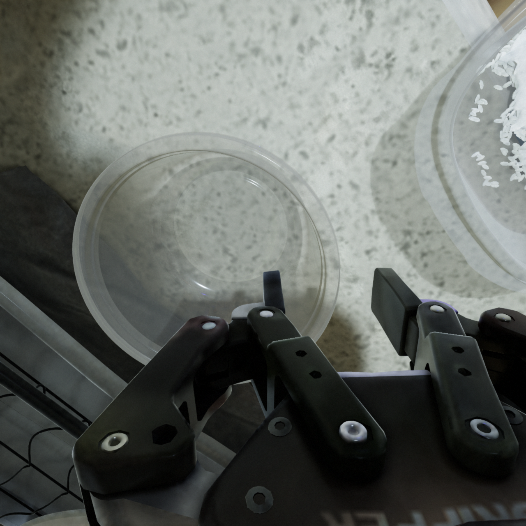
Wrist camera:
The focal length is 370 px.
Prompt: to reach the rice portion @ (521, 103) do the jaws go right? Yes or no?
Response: yes

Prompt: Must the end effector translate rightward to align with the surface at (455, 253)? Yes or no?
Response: yes

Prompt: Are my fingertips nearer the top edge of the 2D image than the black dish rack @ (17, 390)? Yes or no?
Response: Yes.

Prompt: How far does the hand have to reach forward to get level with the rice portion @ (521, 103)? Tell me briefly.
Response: Still 6.7 cm.

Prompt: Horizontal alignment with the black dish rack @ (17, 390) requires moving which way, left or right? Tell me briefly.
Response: Should be left.

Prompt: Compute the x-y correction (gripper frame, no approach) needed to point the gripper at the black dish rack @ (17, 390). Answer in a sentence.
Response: The gripper should go 17.4 cm left and 7.9 cm down.

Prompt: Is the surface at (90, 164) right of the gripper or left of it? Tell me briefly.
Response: My answer: left.

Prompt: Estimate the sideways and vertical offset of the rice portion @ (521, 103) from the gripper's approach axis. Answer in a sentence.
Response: To line the gripper up with the rice portion @ (521, 103) in its own frame, it should move 11.7 cm right and 7.9 cm up.

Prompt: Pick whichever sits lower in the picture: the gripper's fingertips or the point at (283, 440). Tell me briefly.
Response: The point at (283, 440) is lower in the picture.

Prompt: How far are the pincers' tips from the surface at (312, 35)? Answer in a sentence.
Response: I estimate 14.3 cm.

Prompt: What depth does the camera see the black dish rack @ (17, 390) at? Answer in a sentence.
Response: I'd estimate 22.4 cm.

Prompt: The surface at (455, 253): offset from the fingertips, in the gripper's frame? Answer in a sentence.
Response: The hand-frame displacement from the fingertips to the surface at (455, 253) is 10.4 cm right, 1.4 cm down and 7.9 cm forward.

